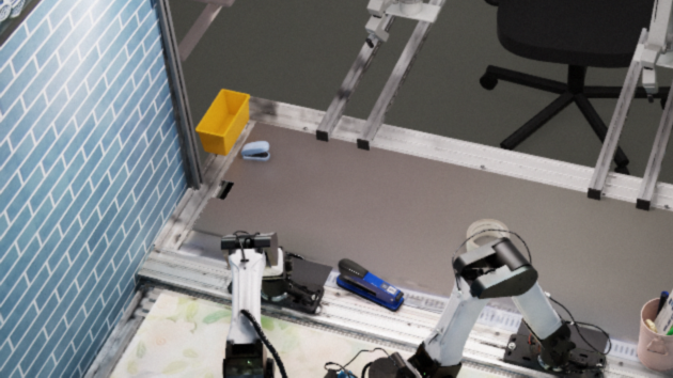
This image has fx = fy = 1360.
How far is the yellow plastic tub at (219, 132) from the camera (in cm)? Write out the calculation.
Physical size: about 16.6 cm
Opposite edges: (205, 151), (241, 93)
Size in pixels = sqrt((241 - 205)^2 + (151 - 93)^2) = 68 px
Distance = focal length * physical size / size in pixels = 1360 * 16.6 / 68 = 332.0 cm
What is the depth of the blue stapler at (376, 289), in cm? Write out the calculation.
Physical size: about 15.4 cm
Opposite edges: (338, 270), (403, 302)
Size in pixels = sqrt((403 - 338)^2 + (302 - 270)^2) = 72 px
Distance = focal length * physical size / size in pixels = 1360 * 15.4 / 72 = 290.9 cm
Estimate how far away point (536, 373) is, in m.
2.738
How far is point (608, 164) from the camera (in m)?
3.112
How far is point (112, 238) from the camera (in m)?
2.816
